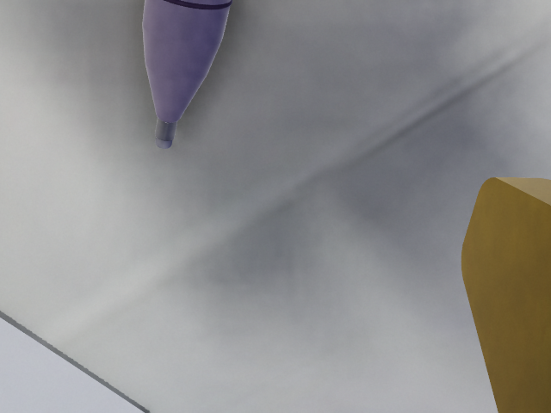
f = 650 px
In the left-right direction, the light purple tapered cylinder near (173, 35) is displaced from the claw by 1.1 cm to the left.
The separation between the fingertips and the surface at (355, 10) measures 12.1 cm.
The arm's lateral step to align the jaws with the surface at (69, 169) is 4.7 cm to the left.
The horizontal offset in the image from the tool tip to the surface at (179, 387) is 1.6 cm to the left.
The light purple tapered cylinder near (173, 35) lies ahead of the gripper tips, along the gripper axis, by 9.1 cm.
